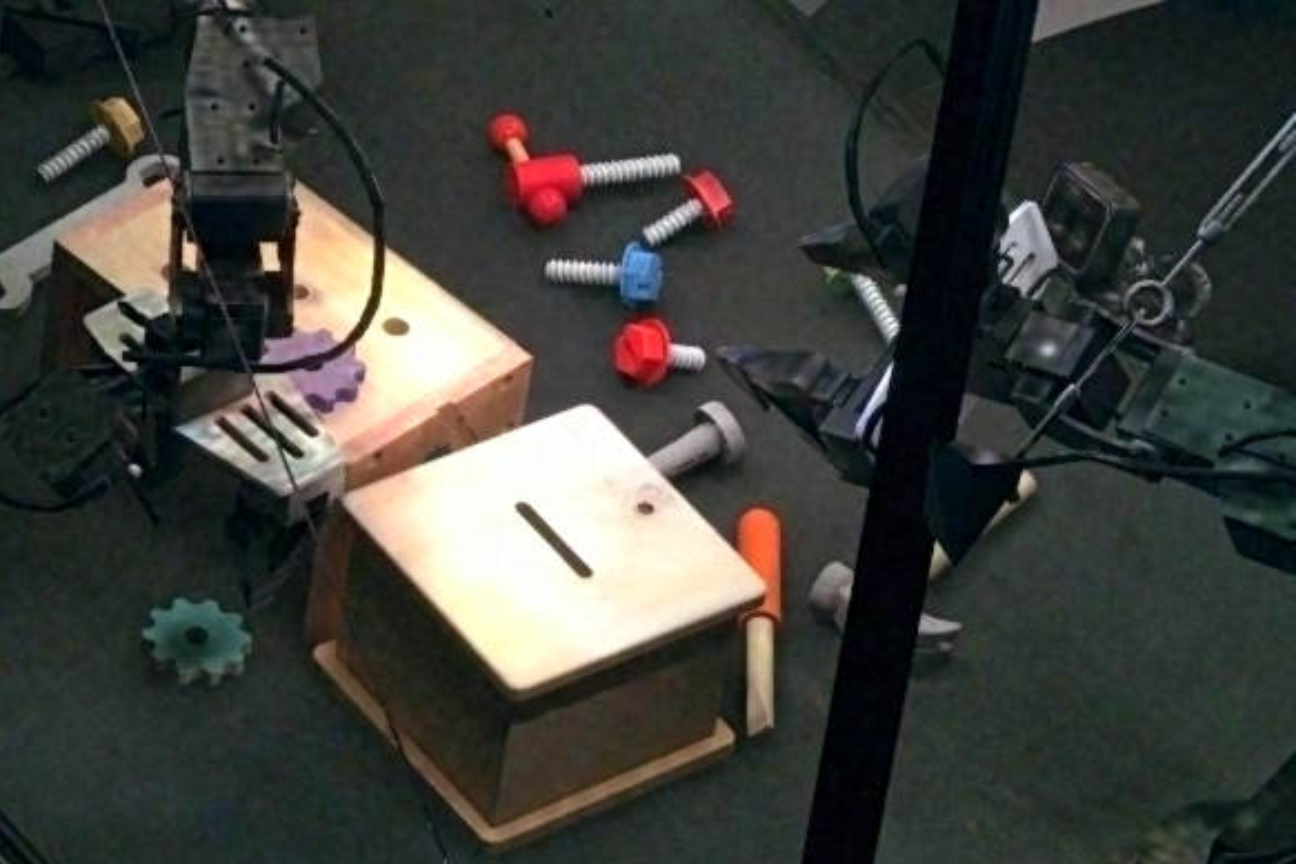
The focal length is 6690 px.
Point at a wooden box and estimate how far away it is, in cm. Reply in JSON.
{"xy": [501, 651], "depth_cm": 311.3}
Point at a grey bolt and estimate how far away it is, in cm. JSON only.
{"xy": [714, 443], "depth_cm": 337.8}
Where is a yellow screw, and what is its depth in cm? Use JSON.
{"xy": [118, 123], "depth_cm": 349.6}
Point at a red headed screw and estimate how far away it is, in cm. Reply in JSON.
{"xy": [656, 352], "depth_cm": 341.8}
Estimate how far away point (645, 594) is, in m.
3.153
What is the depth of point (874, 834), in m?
2.547
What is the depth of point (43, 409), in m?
3.077
